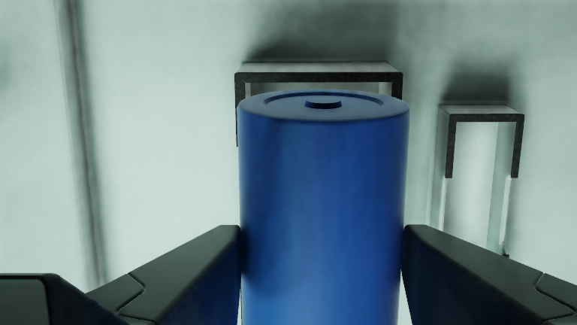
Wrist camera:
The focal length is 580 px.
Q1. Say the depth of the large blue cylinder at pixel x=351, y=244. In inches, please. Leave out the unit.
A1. 4.0

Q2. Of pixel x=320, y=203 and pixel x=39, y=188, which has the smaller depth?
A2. pixel x=320, y=203

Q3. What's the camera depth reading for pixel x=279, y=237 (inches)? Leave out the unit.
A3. 4.0

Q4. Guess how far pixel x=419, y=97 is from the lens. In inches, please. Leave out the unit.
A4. 6.1

